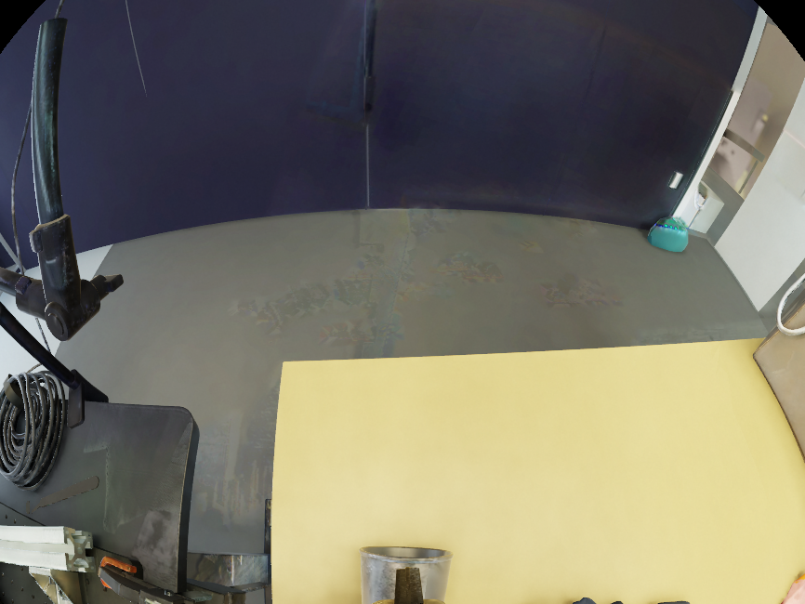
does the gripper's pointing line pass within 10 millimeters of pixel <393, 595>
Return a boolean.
False
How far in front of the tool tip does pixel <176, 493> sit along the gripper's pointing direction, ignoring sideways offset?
90 millimeters
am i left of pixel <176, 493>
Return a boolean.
False
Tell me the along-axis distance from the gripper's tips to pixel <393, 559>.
22 millimeters
